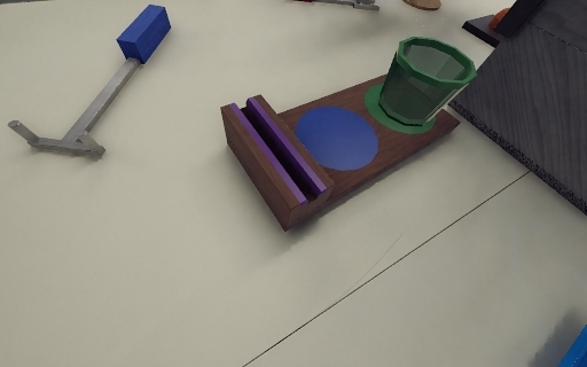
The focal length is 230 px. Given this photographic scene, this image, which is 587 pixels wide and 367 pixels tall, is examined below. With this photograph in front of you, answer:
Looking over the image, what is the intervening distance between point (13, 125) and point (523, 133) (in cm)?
37.5

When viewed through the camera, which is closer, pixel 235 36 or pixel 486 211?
pixel 486 211

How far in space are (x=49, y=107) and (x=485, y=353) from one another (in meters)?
0.336

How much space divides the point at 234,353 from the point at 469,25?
1.577 feet

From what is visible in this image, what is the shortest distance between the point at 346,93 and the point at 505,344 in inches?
8.04

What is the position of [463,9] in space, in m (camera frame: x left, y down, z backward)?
(-0.286, -0.292, -0.383)

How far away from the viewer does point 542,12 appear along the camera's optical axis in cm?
16.1

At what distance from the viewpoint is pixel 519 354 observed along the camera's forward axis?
0.418 feet

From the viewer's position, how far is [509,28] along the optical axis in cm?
17.5

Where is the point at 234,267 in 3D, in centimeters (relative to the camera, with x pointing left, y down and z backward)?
(3.4, 4.9, -13.3)

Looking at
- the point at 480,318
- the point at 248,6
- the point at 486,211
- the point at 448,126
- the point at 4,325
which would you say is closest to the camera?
the point at 4,325

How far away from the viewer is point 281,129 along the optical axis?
14.4 centimetres

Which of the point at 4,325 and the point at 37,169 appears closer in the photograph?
the point at 4,325

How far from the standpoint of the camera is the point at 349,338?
12.2 centimetres

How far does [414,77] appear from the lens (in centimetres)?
16.1

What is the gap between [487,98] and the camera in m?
0.207

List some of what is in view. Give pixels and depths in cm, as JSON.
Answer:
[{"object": "brown wooden stand", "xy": [303, 148], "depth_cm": 13.8}]

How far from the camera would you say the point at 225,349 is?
4.45 inches
